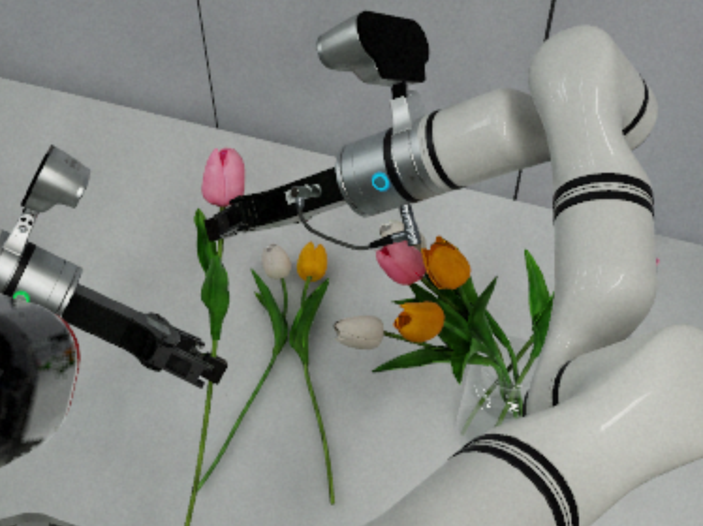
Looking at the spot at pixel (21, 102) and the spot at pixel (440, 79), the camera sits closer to the spot at pixel (440, 79).
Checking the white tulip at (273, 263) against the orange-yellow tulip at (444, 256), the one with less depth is the orange-yellow tulip.
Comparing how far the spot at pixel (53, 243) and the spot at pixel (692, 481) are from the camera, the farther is the spot at pixel (53, 243).
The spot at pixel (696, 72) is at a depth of 3.7 ft.
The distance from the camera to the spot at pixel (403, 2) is 3.9 ft.
